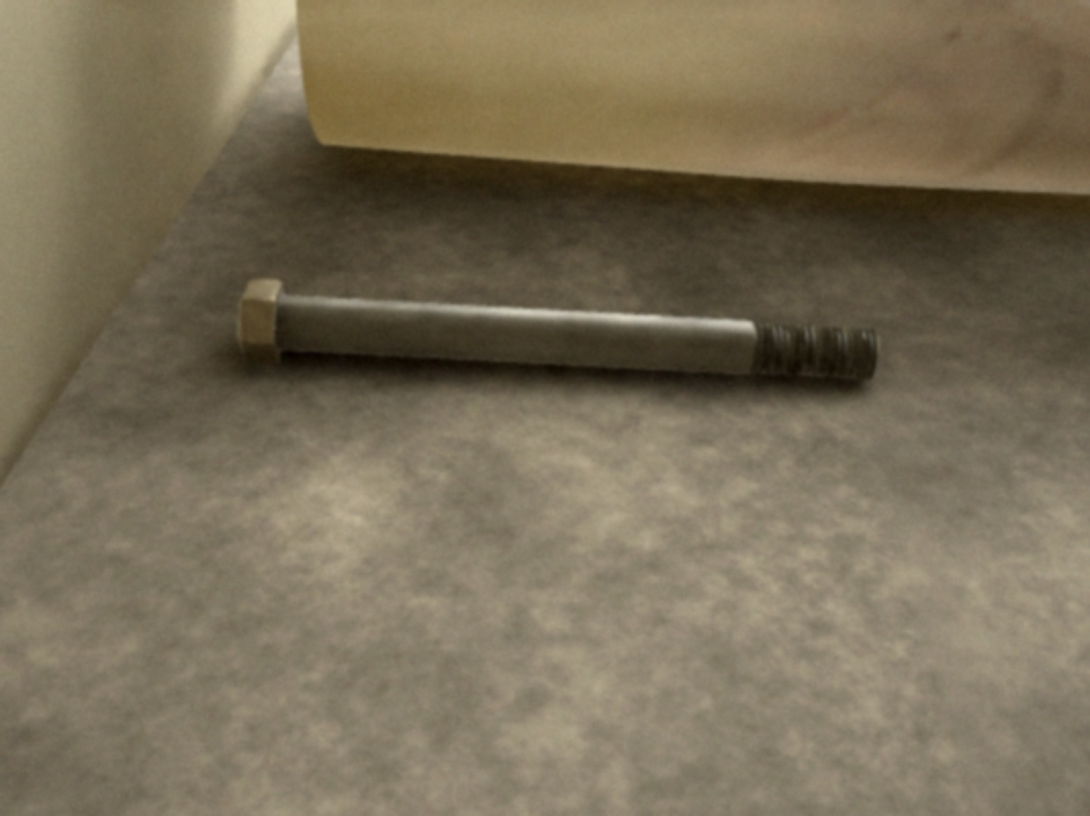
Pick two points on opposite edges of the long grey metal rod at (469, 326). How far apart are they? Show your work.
Actual size ≈ 24.1 cm
Edges: (237, 320), (879, 338)
Size in pixels = √((879 - 237)² + (338 - 320)²) = 642 px
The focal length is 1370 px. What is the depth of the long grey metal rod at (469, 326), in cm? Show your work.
Depth = focal length · actual size / size in pixels = 1370 · 24.1 / 642 = 51.4 cm
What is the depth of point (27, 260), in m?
0.491
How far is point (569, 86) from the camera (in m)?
0.590
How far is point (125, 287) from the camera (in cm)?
60.0
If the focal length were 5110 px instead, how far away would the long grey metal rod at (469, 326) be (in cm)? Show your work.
Depth = focal length · actual size / size in pixels = 5110 · 24.1 / 642 = 191.8 cm
